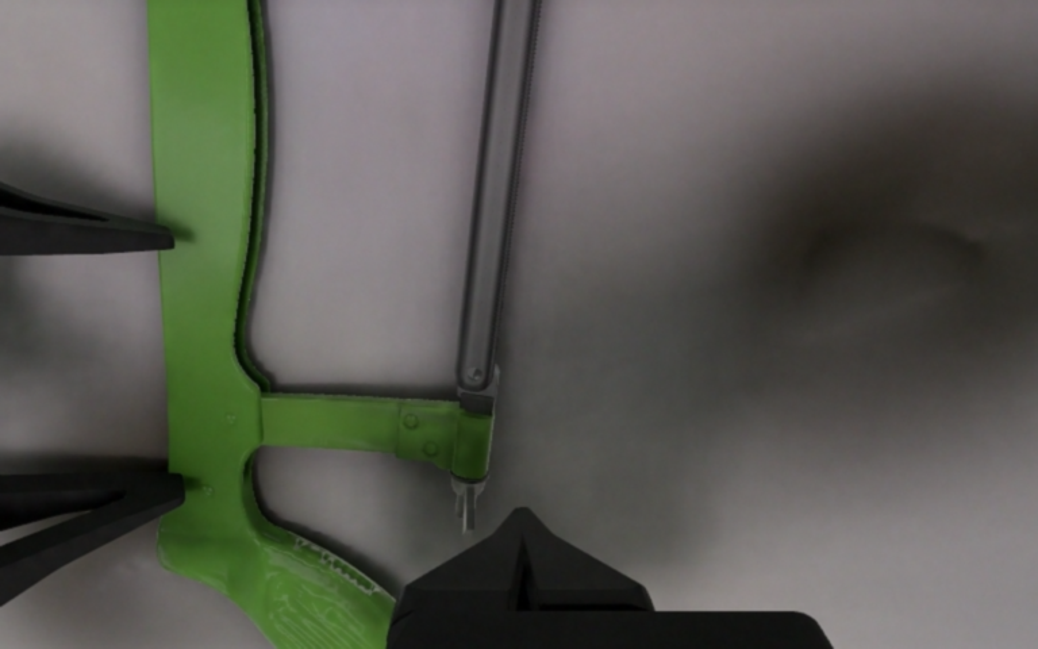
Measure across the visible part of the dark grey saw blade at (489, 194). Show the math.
Actual span ≈ 1.1 cm
Edges: (473, 192), (514, 197)
Apparent span = √((514 - 473)² + (197 - 192)²) = 41 px
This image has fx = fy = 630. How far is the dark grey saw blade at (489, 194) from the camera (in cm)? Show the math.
Depth = focal length · actual span / apparent span = 630 · 1.1 / 41 = 16.9 cm
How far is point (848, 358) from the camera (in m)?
0.197
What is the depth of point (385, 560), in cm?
21.7
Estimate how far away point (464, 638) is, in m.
0.099
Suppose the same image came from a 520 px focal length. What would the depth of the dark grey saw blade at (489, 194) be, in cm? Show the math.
Depth = focal length · actual span / apparent span = 520 · 1.1 / 41 = 14.0 cm
